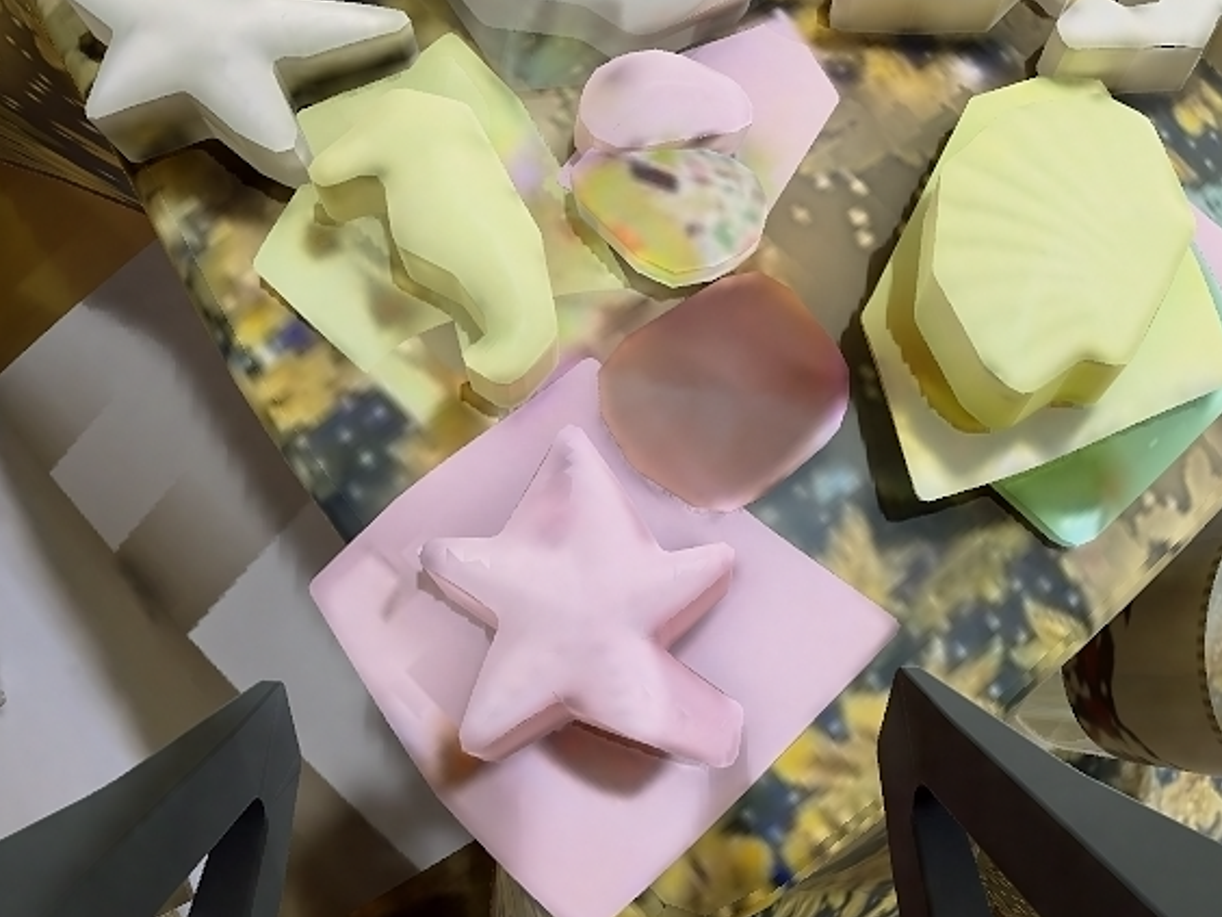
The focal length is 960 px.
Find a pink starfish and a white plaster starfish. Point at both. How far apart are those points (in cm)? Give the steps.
Pink starfish: pixel (653, 688), depth ~ 15.7 cm
White plaster starfish: pixel (248, 29), depth ~ 17.0 cm
Gap in the image plane ~ 14.9 cm
Depth gap = 17.0 - 15.7 = 1.3 cm
Straight-line distance = sqrt(gap in the image plane**2 + depth gap**2) = sqrt(14.9**2 + 1.3**2) = 15.0 cm
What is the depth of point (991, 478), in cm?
16.7
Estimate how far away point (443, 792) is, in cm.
17.3
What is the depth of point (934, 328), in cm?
16.5
